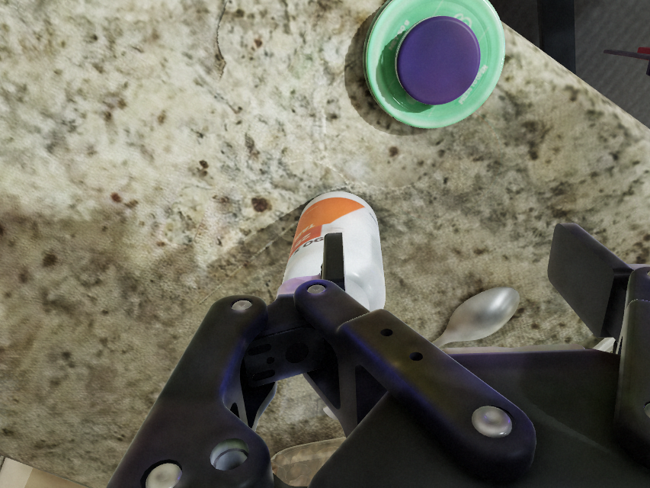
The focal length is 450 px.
[INFO] real distance point column 299, row 239 to the metal spoon at pixel column 475, row 325: 0.145 metres.
[INFO] estimated 3D distance, point column 49, row 101 to point column 118, row 470: 0.260 metres.
[INFO] point column 429, row 388 → point column 282, row 39 length: 0.217 metres.
[INFO] point column 118, row 470 vs the metal spoon at pixel column 475, row 325 closest: Point column 118, row 470.
[INFO] point column 619, row 479 → point column 197, row 372 length: 0.072 metres.
[INFO] closer one (point column 197, row 372, point column 49, row 101): Point column 197, row 372.
[INFO] depth at point column 282, row 39: 0.240 metres.
[INFO] sensor-to-point column 299, row 239 distance: 0.234 metres.
